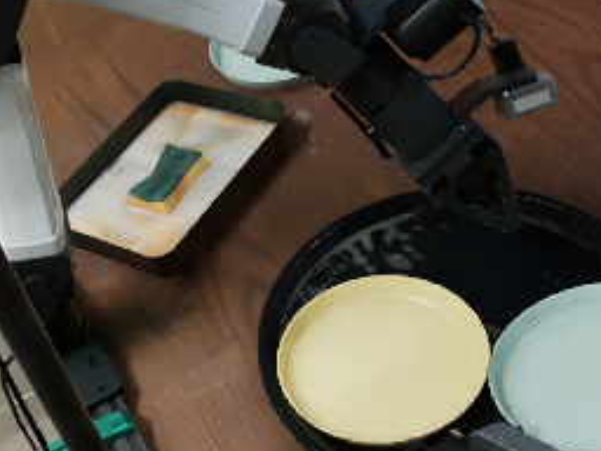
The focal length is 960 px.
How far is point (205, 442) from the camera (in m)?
0.864
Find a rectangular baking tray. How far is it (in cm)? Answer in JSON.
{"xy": [242, 130], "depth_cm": 113.6}
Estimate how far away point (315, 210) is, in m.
1.032
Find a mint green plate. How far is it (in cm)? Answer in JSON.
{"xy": [595, 400], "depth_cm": 77.6}
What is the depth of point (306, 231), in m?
1.014
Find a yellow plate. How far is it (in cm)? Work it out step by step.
Pixel: (404, 351)
Endpoints: (277, 360), (490, 360)
Apparent span = 490 − 277 = 213 px
Physical span ≈ 18.7 cm
Depth = focal length × physical span ÷ apparent span = 960 × 18.7 ÷ 213 = 84.3 cm
